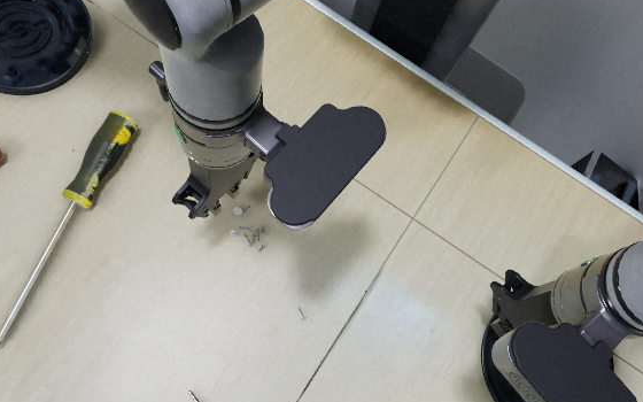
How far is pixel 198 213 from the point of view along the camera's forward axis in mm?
511

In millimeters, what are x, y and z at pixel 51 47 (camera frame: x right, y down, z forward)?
(-291, -165, 652)

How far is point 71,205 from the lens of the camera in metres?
0.593

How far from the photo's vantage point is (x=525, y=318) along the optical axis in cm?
50.9

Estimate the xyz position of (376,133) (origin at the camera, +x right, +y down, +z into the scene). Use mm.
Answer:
(36, -44, 390)

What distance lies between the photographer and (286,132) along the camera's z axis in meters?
0.381

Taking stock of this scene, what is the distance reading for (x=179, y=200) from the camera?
51.0 cm

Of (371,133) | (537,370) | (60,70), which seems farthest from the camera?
(60,70)

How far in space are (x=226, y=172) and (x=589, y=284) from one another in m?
0.288

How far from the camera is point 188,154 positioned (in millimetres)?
431

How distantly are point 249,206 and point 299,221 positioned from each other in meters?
0.276

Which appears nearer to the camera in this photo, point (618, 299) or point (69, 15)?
point (618, 299)

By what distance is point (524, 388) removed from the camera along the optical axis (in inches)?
14.65

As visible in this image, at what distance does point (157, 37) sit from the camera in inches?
10.49

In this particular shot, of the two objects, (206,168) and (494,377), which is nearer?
(206,168)

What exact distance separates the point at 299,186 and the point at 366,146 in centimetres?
5.3

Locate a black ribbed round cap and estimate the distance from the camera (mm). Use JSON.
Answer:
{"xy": [4, 16], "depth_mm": 653}
